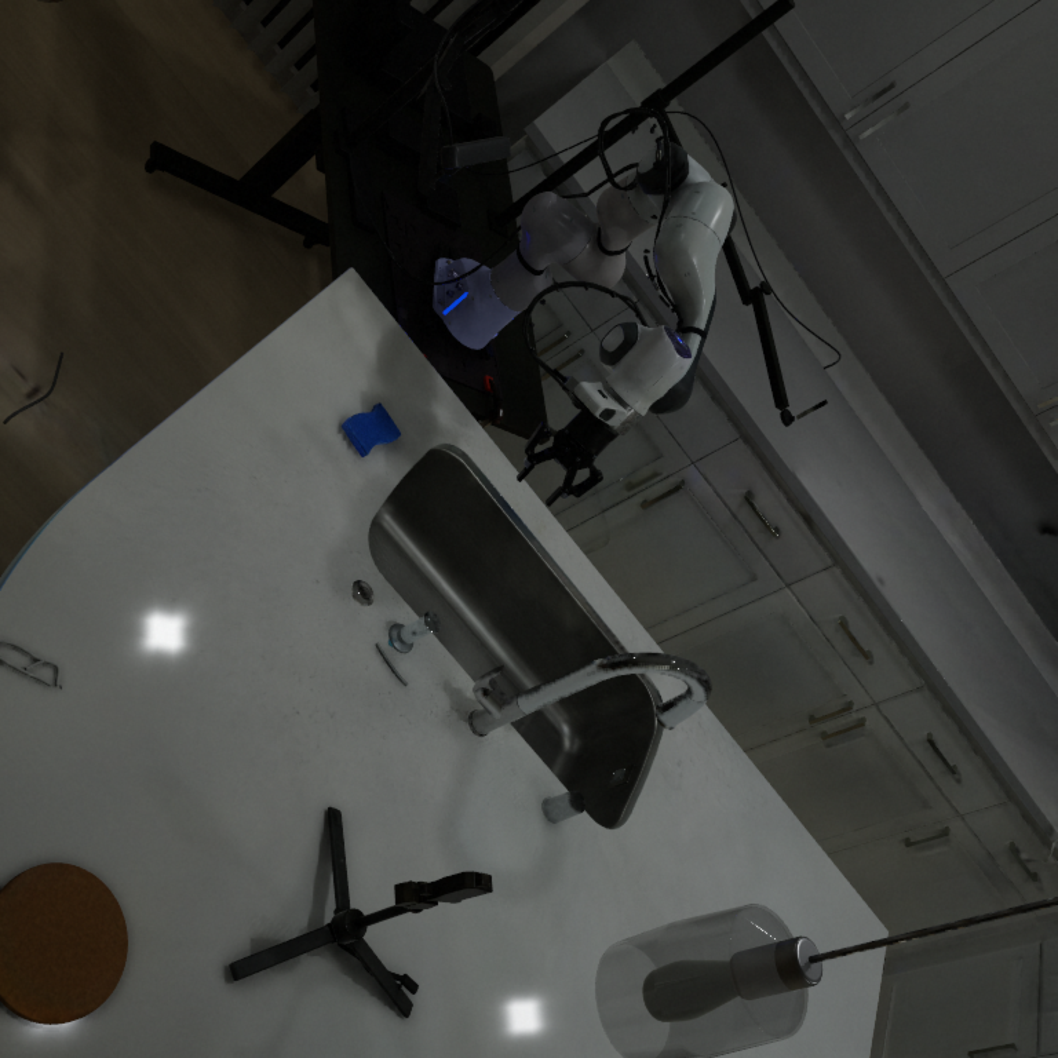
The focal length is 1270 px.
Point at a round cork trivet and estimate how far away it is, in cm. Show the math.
Position in the image: (54, 953)
Endpoints: (64, 864), (64, 1023)
Apparent span = 1023 - 864 = 159 px
Actual span ≈ 18.1 cm
Depth = focal length * actual span / apparent span = 1270 * 18.1 / 159 = 144.6 cm
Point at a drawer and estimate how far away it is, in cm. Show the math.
Position in the image: (751, 496)
Endpoints: (717, 449), (810, 574)
Apparent span = sqrt((810 - 717)^2 + (574 - 449)^2) = 156 px
Actual span ≈ 47.3 cm
Depth = focal length * actual span / apparent span = 1270 * 47.3 / 156 = 385.1 cm
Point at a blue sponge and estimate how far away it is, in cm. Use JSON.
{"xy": [357, 430], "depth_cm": 223.2}
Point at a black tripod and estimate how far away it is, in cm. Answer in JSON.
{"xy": [466, 883], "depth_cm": 160.6}
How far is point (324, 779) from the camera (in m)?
1.89
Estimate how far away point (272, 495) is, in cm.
205.1
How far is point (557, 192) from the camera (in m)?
3.36
